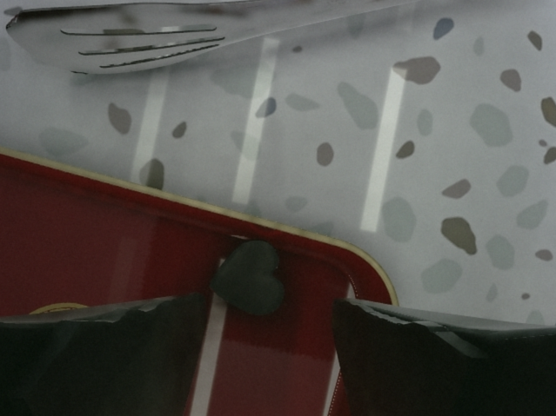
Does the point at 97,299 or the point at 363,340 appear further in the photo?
the point at 97,299

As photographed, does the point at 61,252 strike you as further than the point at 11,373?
Yes

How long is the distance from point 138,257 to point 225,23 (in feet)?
0.310

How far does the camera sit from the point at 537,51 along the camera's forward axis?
14.1cm

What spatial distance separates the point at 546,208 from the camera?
14.1 cm

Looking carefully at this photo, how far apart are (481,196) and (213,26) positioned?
0.137 metres

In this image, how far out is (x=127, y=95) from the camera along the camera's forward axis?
133 millimetres

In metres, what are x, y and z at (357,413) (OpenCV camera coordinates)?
(0.019, 0.049, 0.076)

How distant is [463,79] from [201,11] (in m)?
0.112

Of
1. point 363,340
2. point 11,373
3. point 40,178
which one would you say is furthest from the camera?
point 40,178

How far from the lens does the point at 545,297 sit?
14.1 centimetres

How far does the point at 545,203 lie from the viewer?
14.1 cm

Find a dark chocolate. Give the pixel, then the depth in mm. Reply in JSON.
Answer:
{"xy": [264, 297], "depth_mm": 120}

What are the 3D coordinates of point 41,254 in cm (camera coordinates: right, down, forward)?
(-9.6, 1.9, 12.7)

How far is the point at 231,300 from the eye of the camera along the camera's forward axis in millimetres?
118

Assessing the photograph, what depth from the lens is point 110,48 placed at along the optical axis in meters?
0.109

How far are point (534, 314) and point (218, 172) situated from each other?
0.495 feet

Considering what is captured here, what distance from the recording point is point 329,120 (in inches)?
5.38
